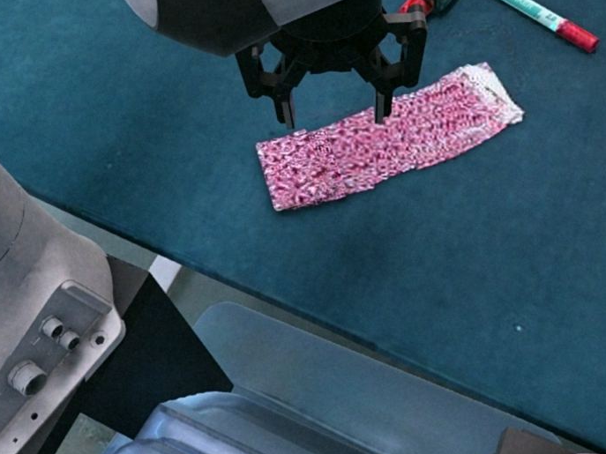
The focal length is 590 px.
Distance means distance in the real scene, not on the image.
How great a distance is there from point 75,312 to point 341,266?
0.238m

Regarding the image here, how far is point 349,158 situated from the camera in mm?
616

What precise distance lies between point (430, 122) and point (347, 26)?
27.7cm

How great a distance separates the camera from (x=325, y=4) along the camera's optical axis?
0.769 feet

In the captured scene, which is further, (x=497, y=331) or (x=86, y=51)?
(x=86, y=51)

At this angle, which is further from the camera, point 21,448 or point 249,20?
point 21,448

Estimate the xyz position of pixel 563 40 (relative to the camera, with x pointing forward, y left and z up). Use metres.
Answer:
(0.671, -0.292, 0.209)

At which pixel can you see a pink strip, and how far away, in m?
[372,152], 0.617 m

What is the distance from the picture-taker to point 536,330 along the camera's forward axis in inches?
20.21

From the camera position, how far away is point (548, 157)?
59.7 cm

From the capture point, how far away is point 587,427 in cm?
47.2

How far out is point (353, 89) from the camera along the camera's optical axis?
0.664 metres

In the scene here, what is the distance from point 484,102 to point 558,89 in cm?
8.1

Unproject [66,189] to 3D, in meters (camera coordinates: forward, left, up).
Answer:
(0.632, 0.254, 0.041)

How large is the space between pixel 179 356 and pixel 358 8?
48.8 cm

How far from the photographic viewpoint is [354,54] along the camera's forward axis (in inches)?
16.40

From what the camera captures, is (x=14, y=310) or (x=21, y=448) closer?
(x=14, y=310)

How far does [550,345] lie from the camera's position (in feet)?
1.660
